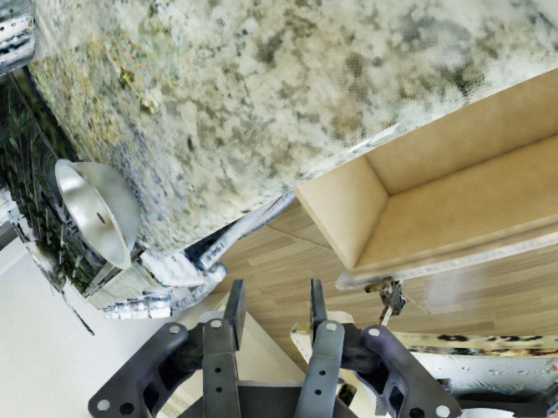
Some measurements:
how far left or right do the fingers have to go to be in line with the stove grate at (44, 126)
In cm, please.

About 31.4 centimeters left, I think.

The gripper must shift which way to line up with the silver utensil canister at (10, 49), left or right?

From what I can see, left.

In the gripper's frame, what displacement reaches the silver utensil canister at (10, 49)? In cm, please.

Using the gripper's own axes, the move from the fingertips to the silver utensil canister at (10, 49) is 31.4 centimeters left, 21.3 centimeters up and 12.9 centimeters forward.

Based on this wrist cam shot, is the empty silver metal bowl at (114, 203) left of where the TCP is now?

Yep.

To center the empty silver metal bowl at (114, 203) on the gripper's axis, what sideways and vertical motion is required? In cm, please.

To line the gripper up with the empty silver metal bowl at (114, 203) in its own frame, it should move 15.5 centimeters left and 2.5 centimeters up.

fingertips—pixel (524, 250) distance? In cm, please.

Something like 32.1 centimeters.

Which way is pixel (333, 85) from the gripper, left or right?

It's right for pixel (333, 85).

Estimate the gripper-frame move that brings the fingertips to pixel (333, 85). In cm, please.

The hand-frame displacement from the fingertips to pixel (333, 85) is 2.8 centimeters right, 11.3 centimeters up and 0.7 centimeters forward.

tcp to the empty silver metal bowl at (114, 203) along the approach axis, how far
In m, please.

The empty silver metal bowl at (114, 203) is 0.095 meters ahead.

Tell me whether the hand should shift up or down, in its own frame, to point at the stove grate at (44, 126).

In the tool frame, the vertical direction toward the stove grate at (44, 126) is up.

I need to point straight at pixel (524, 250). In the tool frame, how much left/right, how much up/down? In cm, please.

The in-plane displacement from the gripper axis to pixel (524, 250) amounts to 29.4 centimeters right and 4.1 centimeters down.

